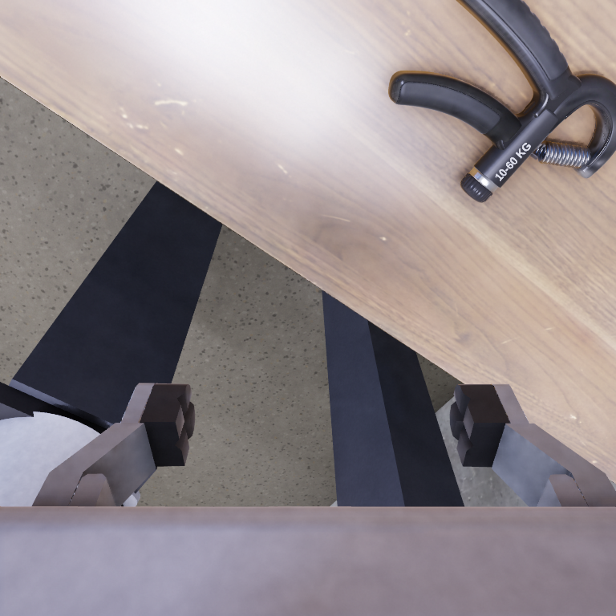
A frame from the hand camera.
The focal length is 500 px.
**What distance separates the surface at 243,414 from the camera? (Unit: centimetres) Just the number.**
167.4

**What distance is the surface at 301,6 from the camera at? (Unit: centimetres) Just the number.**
29.4

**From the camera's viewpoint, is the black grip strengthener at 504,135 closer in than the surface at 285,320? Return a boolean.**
True

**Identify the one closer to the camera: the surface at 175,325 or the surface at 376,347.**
surface at 175,325

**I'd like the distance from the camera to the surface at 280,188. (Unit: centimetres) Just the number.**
35.4

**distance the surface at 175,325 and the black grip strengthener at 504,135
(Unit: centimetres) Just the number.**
46.4

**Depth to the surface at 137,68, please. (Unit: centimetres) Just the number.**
31.0

